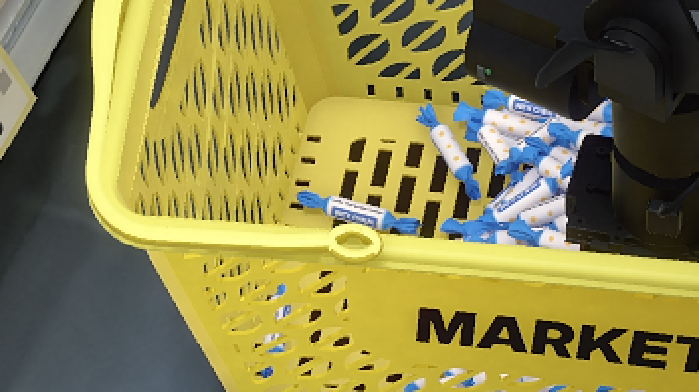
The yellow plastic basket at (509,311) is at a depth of 143 centimeters.
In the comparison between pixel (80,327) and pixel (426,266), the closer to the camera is pixel (426,266).
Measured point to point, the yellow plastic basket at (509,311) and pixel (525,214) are 21 centimeters apart.
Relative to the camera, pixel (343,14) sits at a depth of 168 centimeters.
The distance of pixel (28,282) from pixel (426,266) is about 36 centimeters.
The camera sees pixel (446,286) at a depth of 142 centimeters.
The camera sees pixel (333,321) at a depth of 147 centimeters.
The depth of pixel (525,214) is 163 centimeters.
